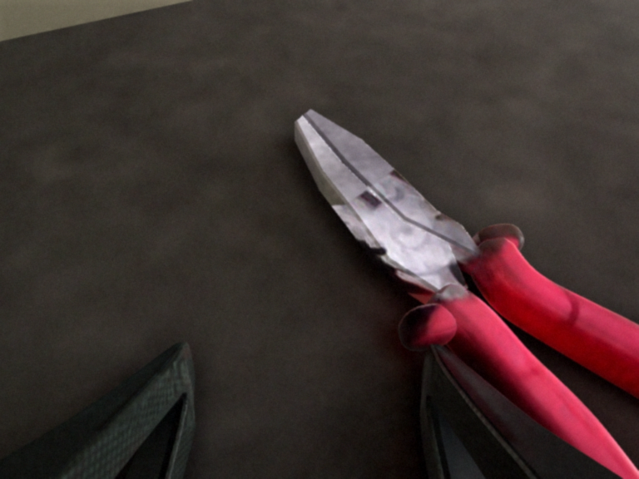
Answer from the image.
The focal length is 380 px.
what is distance of point 182,440 to the camera
Use a full sentence.
=> In this image, the depth of point 182,440 is roughly 8.7cm.
Say the depth of point 622,366. Use a full sentence.
=> Point 622,366 sits 9.3cm from the camera.
What's the z-distance of point 92,451 from the camera? Use a full sentence.
=> The camera is separated from point 92,451 by 5.6cm.
For the log: distance between point 141,466 and the red handled pliers at 398,250? Use a full sentence.
=> The vector from point 141,466 to the red handled pliers at 398,250 has a length of 8.0cm.
